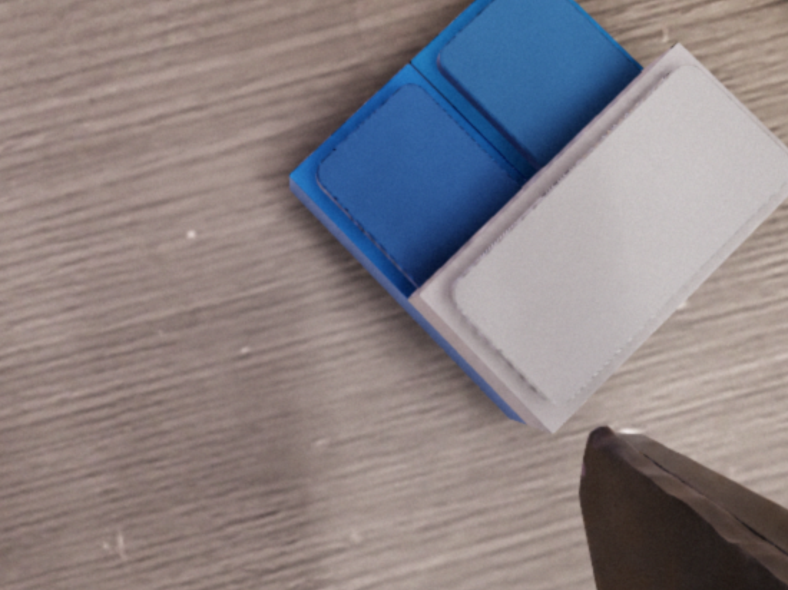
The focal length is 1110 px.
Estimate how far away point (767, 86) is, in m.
0.232
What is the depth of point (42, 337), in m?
0.223
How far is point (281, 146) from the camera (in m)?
0.229
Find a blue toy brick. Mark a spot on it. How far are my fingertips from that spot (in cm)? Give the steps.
Where the fingertips would meet: at (279, 404), depth: about 12.7 cm
Blue toy brick: at (530, 110), depth: about 20.6 cm
Forward = object depth - fingertip depth = 20.6 - 12.7 = 7.9 cm
Right of the fingertips: about 4.5 cm
Down from the fingertips: about -3.8 cm
Distance = sqrt(forward^2 + right^2 + down^2) = sqrt(7.9^2 + 4.5^2 + (-3.8)^2) = 9.9 cm
